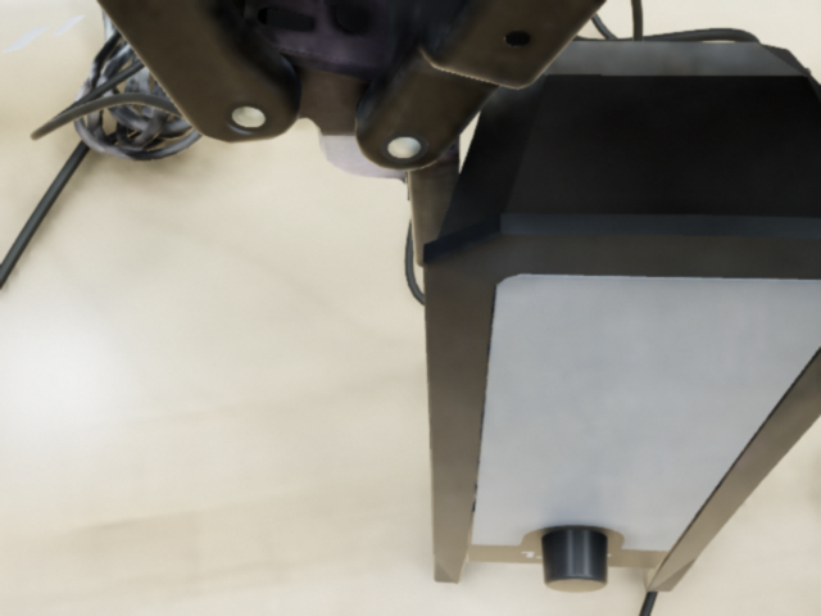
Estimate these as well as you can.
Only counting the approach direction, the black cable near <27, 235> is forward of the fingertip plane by 115 mm.
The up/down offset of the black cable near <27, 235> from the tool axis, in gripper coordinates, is 57 mm up.
